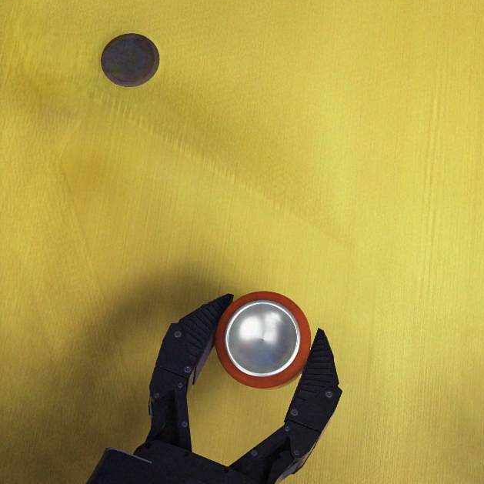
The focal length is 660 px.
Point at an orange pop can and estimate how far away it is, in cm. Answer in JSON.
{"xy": [255, 331], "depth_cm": 45.6}
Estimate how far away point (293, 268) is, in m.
0.611
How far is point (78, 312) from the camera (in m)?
0.595
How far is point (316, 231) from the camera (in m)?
0.620
